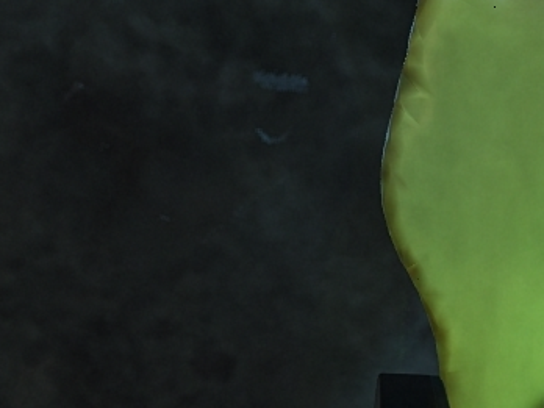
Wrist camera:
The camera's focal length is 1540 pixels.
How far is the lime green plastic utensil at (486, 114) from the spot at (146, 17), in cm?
approx. 7.9 cm

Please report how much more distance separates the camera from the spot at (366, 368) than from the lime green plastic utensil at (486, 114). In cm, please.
approx. 8.2 cm

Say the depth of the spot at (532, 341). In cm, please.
approx. 16.3 cm

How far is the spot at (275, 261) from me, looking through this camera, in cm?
approx. 23.2 cm

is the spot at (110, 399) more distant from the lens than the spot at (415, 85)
yep

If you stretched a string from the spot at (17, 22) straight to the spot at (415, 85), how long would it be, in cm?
approx. 8.4 cm

